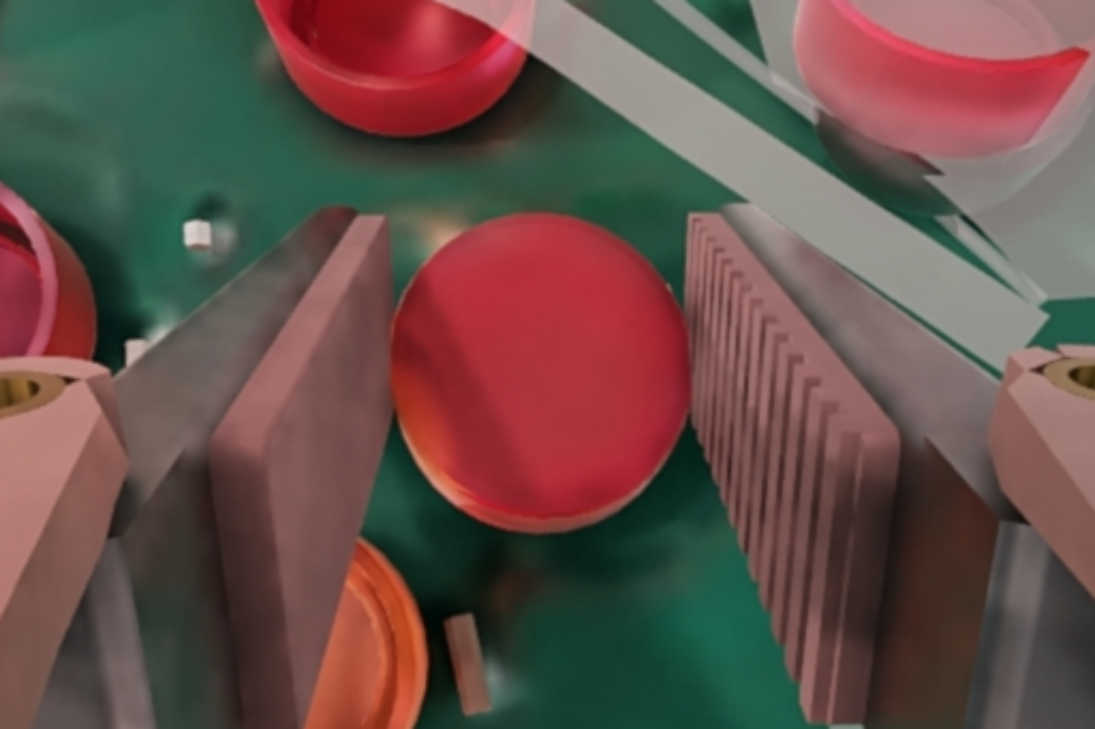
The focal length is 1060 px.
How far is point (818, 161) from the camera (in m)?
0.133
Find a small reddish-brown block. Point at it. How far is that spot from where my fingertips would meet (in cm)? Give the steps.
Where the fingertips would meet: pixel (539, 308), depth ~ 11.0 cm
Small reddish-brown block: pixel (471, 663), depth ~ 11.5 cm
Forward = object depth - fingertip depth = 11.5 - 11.0 = 0.5 cm
Right of the fingertips ~ -0.8 cm
Down from the fingertips ~ 3.8 cm
Total distance = sqrt(forward**2 + right**2 + down**2) = sqrt(0.5**2 + (-0.8)**2 + 3.8**2) = 3.9 cm
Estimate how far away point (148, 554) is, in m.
0.046
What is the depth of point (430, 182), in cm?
13.0
